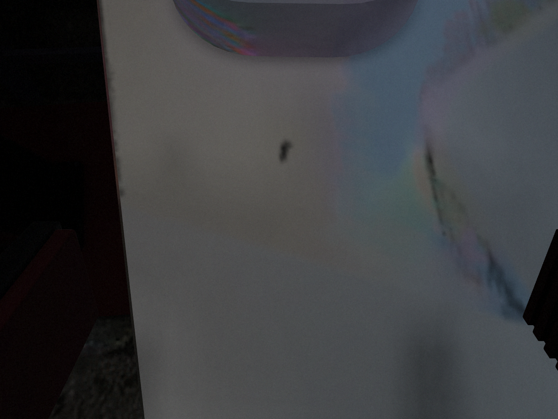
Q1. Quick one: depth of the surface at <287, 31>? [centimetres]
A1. Approx. 14.4 centimetres

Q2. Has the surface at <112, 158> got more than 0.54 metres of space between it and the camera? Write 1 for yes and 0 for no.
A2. 1

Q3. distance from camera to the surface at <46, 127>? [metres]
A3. Approx. 0.975 metres

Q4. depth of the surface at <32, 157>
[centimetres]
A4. Approx. 78.6 centimetres

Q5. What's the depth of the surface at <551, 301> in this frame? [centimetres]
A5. Approx. 7.9 centimetres

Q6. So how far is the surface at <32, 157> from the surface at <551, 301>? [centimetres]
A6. Approx. 86.7 centimetres

